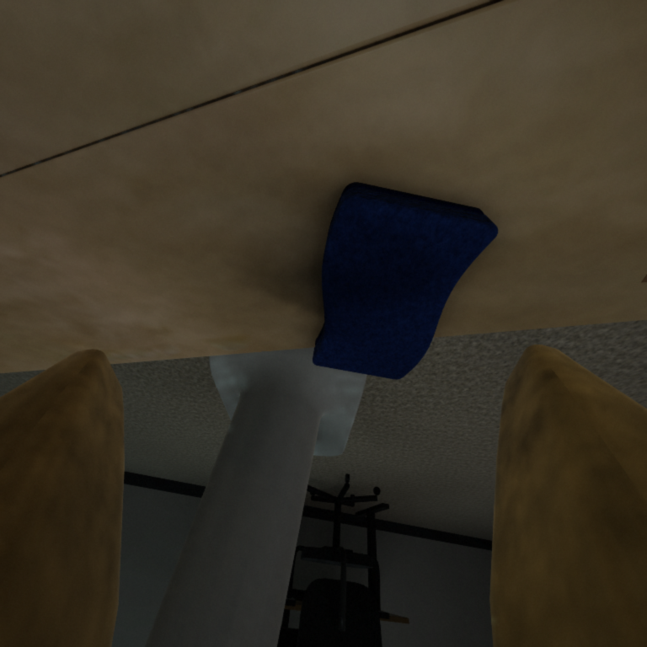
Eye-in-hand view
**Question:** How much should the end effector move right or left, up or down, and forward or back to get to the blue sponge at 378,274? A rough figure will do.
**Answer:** right: 3 cm / up: 1 cm / forward: 5 cm

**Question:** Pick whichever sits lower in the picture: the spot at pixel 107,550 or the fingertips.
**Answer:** the spot at pixel 107,550

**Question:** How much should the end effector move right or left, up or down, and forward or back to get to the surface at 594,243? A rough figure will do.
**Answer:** right: 13 cm / up: 2 cm / forward: 6 cm

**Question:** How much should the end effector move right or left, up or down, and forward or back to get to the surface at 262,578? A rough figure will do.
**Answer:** left: 7 cm / down: 38 cm / forward: 4 cm

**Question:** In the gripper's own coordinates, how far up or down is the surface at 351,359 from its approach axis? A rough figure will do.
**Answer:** down: 5 cm

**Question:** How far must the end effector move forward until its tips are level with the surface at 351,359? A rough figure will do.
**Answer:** 7 cm

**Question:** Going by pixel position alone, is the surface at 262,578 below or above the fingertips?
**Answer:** below

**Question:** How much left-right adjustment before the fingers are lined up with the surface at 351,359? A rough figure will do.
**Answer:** right: 2 cm

